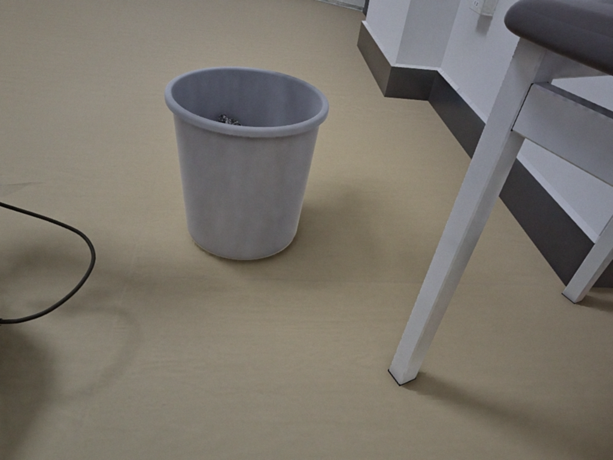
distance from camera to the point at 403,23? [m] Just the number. 1.274
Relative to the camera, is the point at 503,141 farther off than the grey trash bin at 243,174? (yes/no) No
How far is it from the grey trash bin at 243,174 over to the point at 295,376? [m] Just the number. 0.267
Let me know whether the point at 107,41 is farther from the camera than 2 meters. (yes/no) No
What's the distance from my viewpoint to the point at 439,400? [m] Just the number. 0.551
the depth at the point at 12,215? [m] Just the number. 0.723
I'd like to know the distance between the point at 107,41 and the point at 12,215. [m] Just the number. 0.967
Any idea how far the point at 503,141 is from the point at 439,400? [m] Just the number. 0.338
